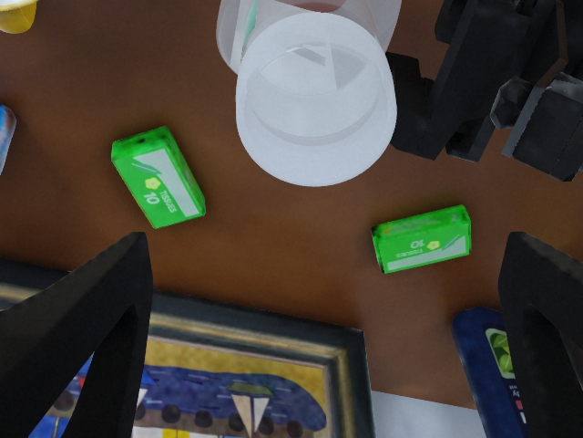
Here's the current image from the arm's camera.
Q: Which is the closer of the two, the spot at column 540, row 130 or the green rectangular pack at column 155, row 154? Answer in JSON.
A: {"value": "spot at column 540, row 130"}
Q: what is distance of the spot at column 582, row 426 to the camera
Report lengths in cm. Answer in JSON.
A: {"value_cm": 11.3}
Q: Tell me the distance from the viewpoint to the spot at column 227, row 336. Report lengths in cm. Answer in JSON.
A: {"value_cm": 64.2}
